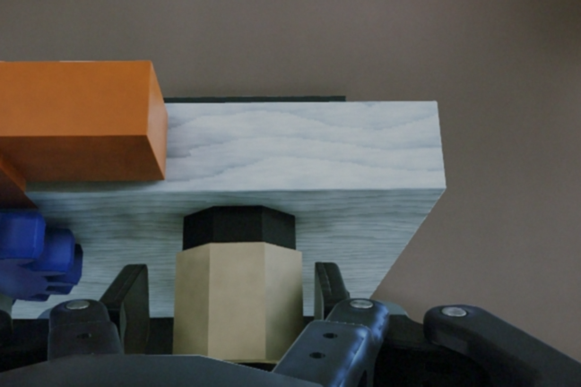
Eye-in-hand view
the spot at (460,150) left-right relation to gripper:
right
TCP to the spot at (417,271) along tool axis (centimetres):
16.2
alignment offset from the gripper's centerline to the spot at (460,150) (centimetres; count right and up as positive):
11.7, 2.2
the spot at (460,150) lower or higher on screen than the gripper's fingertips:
higher
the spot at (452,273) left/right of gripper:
right
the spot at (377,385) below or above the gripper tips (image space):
below
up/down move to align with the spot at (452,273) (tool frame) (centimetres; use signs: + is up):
-4.0
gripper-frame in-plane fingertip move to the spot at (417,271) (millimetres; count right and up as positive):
88, -39
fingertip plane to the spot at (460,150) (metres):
0.196
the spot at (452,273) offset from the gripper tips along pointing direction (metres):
0.162
